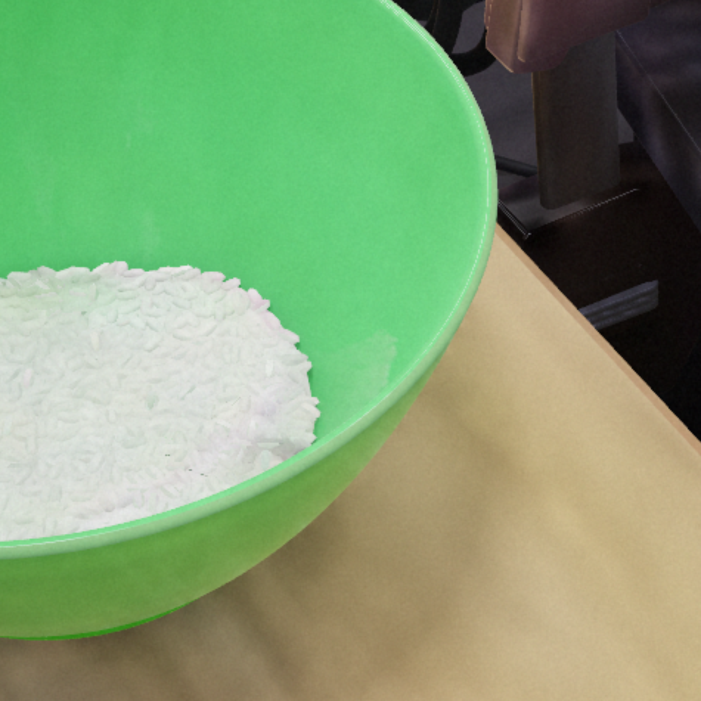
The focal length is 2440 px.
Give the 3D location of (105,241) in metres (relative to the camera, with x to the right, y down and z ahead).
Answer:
(-0.048, -0.022, 0.483)

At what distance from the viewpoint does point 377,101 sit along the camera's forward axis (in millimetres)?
446

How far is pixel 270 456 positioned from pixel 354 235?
0.045m

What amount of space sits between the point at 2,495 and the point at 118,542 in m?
0.090

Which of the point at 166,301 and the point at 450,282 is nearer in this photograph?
the point at 450,282

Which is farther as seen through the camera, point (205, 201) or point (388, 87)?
point (205, 201)

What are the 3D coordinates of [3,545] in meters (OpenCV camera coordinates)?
(-0.050, 0.028, 0.354)

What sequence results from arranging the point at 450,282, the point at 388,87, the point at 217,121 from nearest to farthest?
the point at 450,282
the point at 388,87
the point at 217,121

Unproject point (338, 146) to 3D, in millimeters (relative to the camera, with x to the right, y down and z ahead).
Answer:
(-2, -38, 456)

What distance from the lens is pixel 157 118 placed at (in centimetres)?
47.6

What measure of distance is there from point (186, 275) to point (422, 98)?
0.221 ft

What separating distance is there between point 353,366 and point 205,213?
5.2cm

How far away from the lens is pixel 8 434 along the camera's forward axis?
1.476ft

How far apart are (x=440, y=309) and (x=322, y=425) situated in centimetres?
4.7

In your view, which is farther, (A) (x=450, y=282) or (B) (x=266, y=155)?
(B) (x=266, y=155)

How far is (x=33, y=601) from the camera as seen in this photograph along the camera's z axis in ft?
1.223

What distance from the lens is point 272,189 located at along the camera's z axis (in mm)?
468

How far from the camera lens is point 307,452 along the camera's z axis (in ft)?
1.196

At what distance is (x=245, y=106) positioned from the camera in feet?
1.535

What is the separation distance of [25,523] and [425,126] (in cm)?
10.1

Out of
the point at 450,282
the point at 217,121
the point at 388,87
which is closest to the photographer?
the point at 450,282

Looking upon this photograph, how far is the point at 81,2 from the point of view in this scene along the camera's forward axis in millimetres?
469

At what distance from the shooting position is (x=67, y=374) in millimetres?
460
